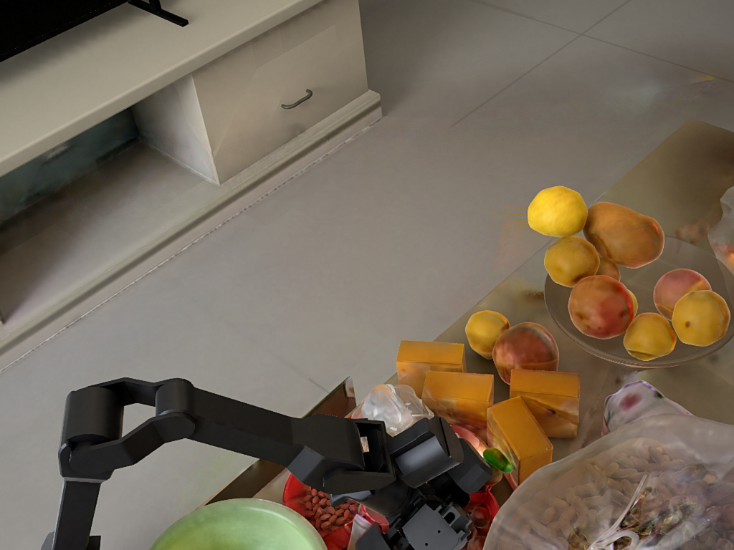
1. depth from camera for the round reddish fruit at (601, 309)
1. 2.0 m
2. 1.2 m
3. 0.8 m
4. 0.5 m
2. 1.2 m
2. What's the distance from my viewpoint to the apple at (707, 321)?
1. 2.5 m
2. 0.6 m
3. 1.2 m
3. 1.2 m
3. Camera distance of pixel (530, 326)?
1. 1.9 m
2. 1.3 m
3. 2.9 m
2. 1.3 m
4. Checking: how far is the large orange fruit at (635, 232) from my camera right now?
1. 2.3 m
2. 0.4 m
3. 0.7 m
4. 1.3 m
4. 1.3 m
5. What's the length of the vector from pixel (432, 298) to the large orange fruit at (635, 232)?
1. 0.9 m
2. 0.4 m
3. 0.6 m
1. 0.9 m
6. Judging from the image, how far is pixel (446, 110) from the round reddish fruit at (601, 309)?
1. 0.9 m
2. 2.8 m
3. 0.5 m
4. 1.6 m
4. 1.6 m
